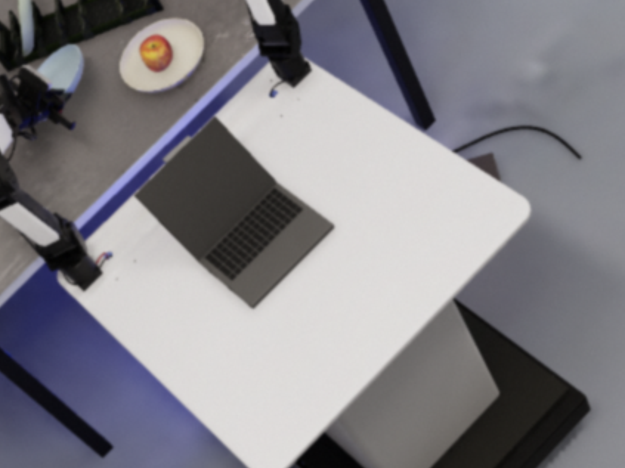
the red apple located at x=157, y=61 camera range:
2.82 m.
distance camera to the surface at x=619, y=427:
2.91 m.
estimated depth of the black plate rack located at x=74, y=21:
3.04 m.
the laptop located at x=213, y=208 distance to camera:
2.55 m.
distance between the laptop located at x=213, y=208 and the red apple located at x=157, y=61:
0.44 m.
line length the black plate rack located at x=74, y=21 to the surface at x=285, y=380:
1.13 m.
